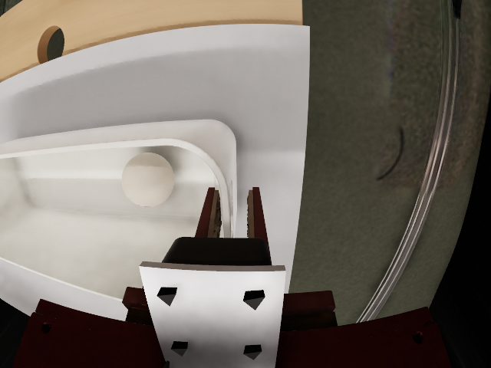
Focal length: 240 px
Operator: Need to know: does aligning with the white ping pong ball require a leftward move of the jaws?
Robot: yes
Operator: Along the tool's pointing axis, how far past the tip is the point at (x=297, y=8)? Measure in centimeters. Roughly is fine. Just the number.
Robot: 10
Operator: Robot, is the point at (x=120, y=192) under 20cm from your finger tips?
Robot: yes
